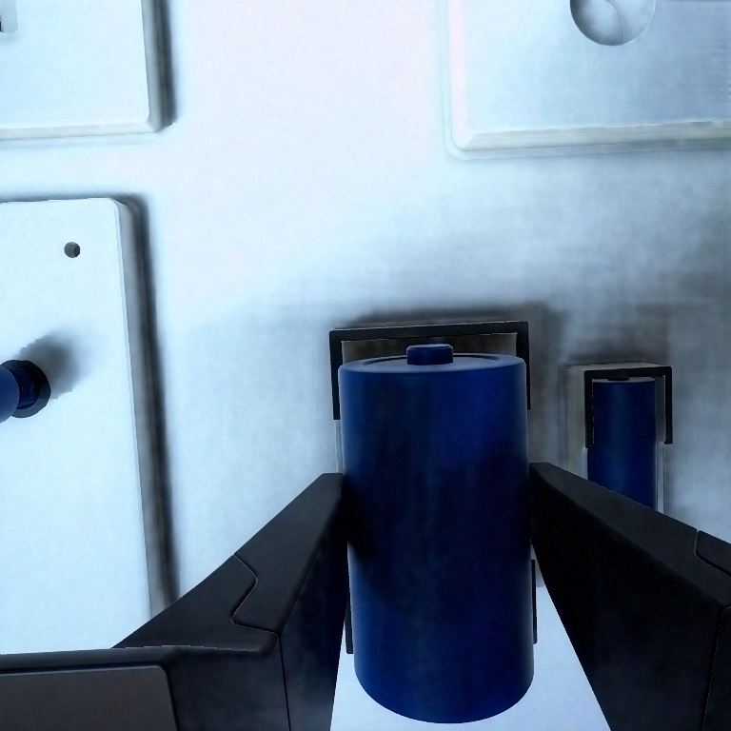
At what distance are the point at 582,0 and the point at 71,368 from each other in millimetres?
138

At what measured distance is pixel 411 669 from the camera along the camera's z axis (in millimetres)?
94

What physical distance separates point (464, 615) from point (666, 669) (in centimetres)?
3.3

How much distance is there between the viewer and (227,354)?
13.4 centimetres

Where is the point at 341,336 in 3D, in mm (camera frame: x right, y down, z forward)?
(-5, -6, 113)

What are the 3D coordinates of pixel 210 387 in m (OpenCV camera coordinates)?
(-0.036, 0.005, 0.134)

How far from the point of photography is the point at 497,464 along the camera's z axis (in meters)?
0.092

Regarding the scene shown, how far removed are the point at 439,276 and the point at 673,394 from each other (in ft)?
0.201

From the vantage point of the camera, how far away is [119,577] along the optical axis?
12.8 cm

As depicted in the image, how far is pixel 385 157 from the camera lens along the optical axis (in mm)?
131

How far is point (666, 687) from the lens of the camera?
0.066m

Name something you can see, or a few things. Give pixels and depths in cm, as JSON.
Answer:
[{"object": "large blue cylinder", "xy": [425, 480], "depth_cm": 9.0}]

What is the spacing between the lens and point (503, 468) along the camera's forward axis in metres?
0.093

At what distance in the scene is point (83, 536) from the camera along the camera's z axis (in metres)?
0.127

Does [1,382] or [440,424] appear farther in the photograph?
[1,382]

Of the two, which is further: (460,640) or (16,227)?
(16,227)

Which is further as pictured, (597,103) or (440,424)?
(597,103)

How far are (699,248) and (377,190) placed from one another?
75mm
